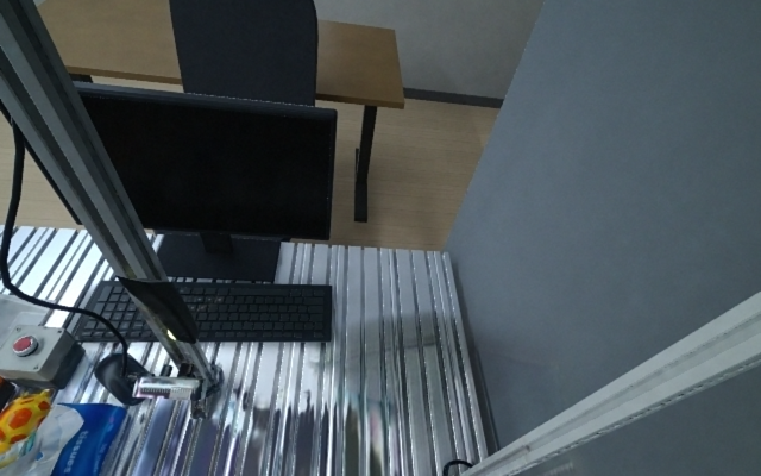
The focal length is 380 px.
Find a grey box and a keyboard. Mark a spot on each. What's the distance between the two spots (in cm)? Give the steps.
Grey box: at (38, 352), depth ≈ 60.1 cm
Keyboard: at (231, 301), depth ≈ 77.1 cm
Difference across the image ≈ 24.2 cm
Depth difference = 77.1 - 60.1 = 17.0 cm
Total distance = √(difference across the image² + depth difference²) = √(24.2² + 17.0²) = 29.6 cm
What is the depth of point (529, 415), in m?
0.602
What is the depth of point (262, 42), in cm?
119.8
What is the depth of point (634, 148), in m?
0.421
